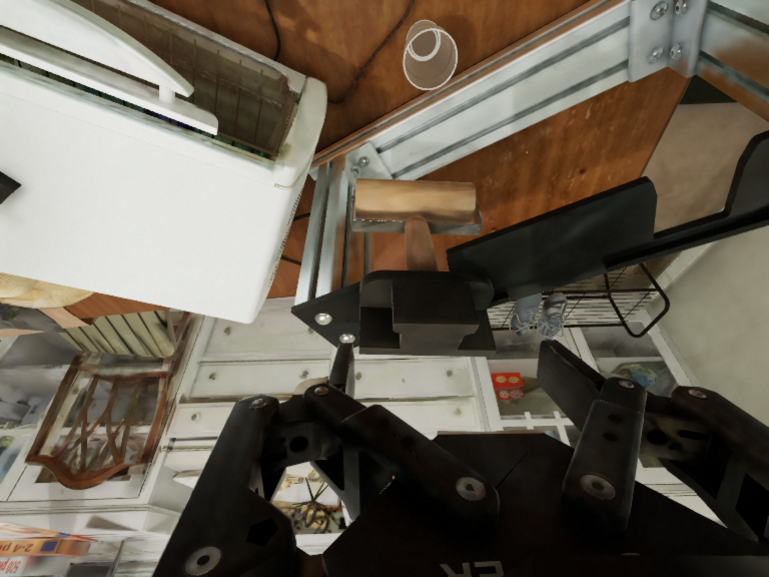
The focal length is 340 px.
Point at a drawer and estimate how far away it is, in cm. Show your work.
Pixel: (444, 376)
Opposite edges: (412, 359), (414, 397)
Size in pixels = sqrt((414 - 412)**2 + (397 - 359)**2) = 38 px
Actual size ~ 18.7 cm
Distance from the camera = focal length * actual size / size in pixels = 340 * 18.7 / 38 = 167.3 cm
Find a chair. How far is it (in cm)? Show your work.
Pixel: (125, 340)
Opposite edges: (62, 381), (165, 410)
Size in pixels = sqrt((165 - 62)**2 + (410 - 381)**2) = 107 px
Actual size ~ 43.5 cm
Distance from the camera = focal length * actual size / size in pixels = 340 * 43.5 / 107 = 138.2 cm
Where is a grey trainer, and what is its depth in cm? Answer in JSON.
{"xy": [519, 316], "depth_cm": 151.1}
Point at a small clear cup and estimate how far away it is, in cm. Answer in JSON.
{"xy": [421, 49], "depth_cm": 37.2}
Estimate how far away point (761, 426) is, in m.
0.092
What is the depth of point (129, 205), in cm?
27.6
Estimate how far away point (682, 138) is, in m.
1.278
